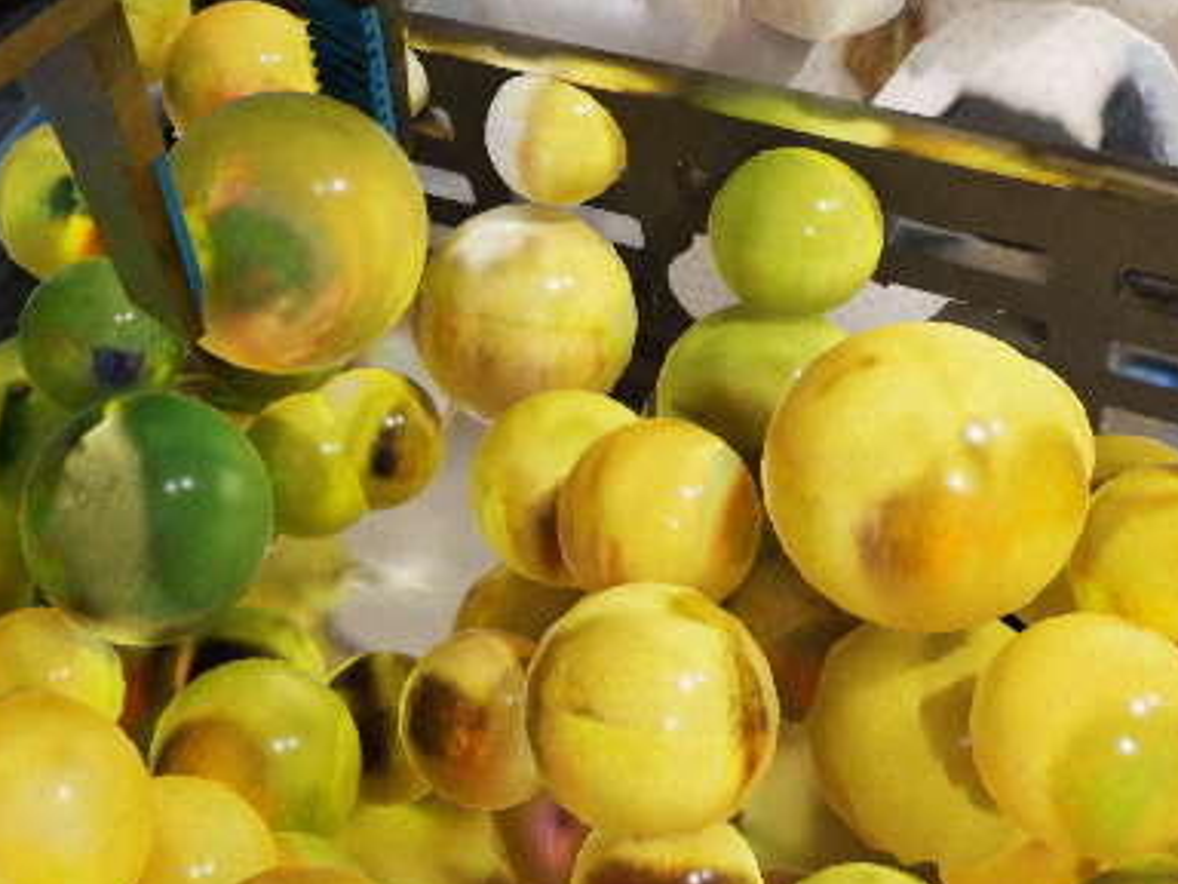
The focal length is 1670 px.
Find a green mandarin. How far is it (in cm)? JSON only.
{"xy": [185, 526], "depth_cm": 37.9}
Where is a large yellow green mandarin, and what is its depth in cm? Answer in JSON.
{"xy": [302, 182], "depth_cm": 28.4}
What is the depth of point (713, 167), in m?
0.399
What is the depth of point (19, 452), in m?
0.452
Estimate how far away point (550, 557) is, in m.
0.379
